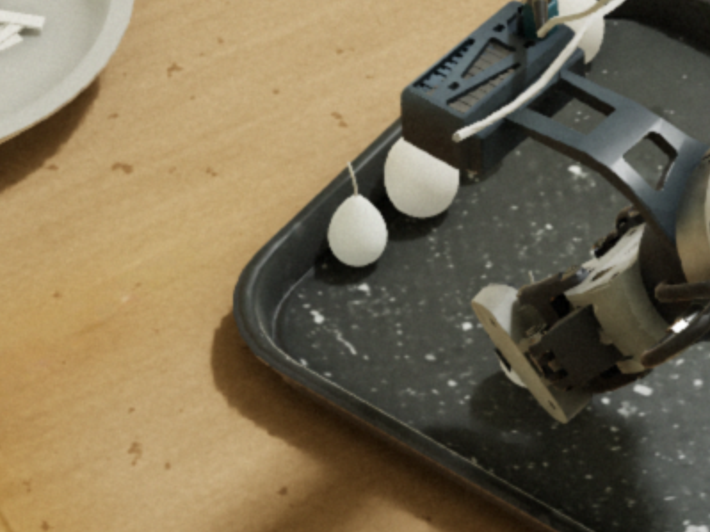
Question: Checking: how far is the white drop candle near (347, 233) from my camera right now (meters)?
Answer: 1.33

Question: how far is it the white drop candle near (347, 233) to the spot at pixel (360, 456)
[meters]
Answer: 0.10

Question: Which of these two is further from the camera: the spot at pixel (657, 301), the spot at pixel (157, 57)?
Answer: spot at pixel (157, 57)

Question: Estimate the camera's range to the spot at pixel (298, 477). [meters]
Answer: 1.28

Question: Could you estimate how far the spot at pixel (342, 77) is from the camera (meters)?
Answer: 1.43

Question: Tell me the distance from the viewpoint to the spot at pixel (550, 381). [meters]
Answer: 1.20

